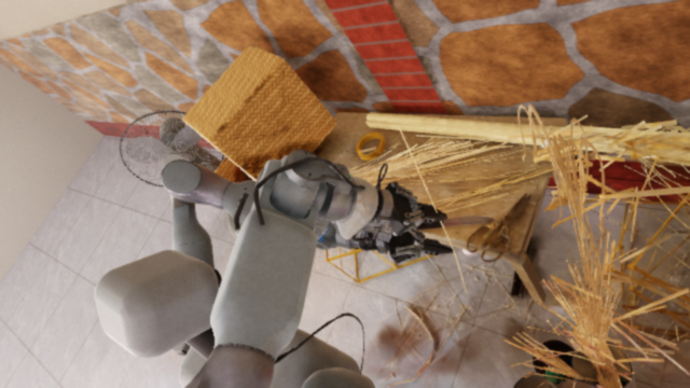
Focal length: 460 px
How much more distant than the sticks at 590,312 is the grey fan at 174,137 in metres?

1.241 metres

Estimate, in the real 3D scene, the distance from the yellow frames at 651,193 to the basket at 259,111. Give it in metres.

1.006 metres

how far away is the yellow frames at 651,193 from the camera in this shot
Give it in metres.

0.840 metres

So how far away from us is the scissors at 521,206 in this picture in metres?

1.127 metres

closer one? the point at 348,234 / the point at 266,130

the point at 348,234

Estimate, in the real 3D scene, the distance from the sticks at 590,312 to the scissors at 521,206. Give it in metres.

0.454 metres

is the basket at 259,111 further away than 3 metres from cam
Yes or no?

no

